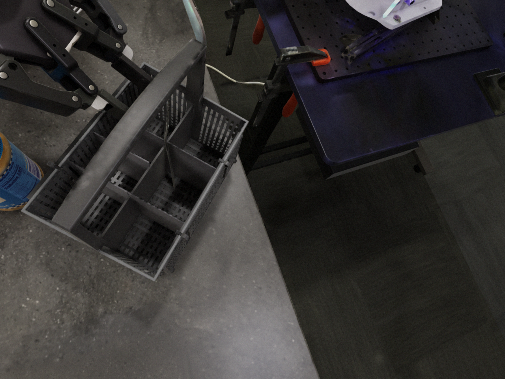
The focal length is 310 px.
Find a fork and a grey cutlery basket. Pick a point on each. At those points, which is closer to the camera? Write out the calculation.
Fork: pixel (165, 133), depth ≈ 33.7 cm
Grey cutlery basket: pixel (117, 149), depth ≈ 24.5 cm
Depths: 24.5 < 33.7
Closer: grey cutlery basket
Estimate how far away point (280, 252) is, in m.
1.462
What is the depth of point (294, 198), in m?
1.556
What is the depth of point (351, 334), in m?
1.425
